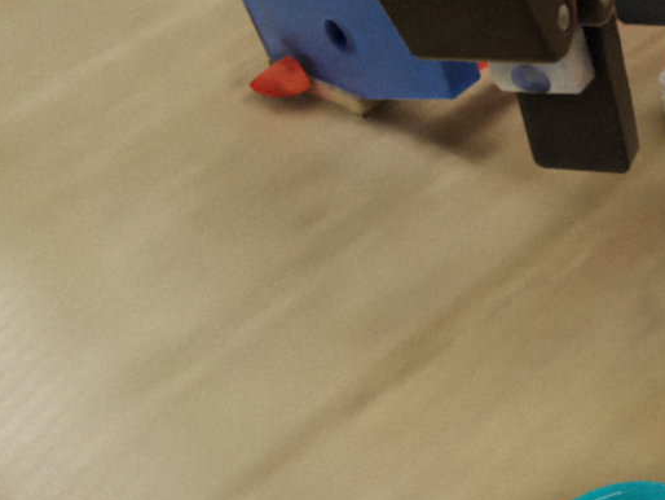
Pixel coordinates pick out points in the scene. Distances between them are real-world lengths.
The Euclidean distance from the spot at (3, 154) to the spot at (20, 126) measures 0.9 in.
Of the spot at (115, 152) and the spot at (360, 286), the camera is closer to the spot at (360, 286).
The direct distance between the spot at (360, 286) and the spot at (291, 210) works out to 2.4 in.
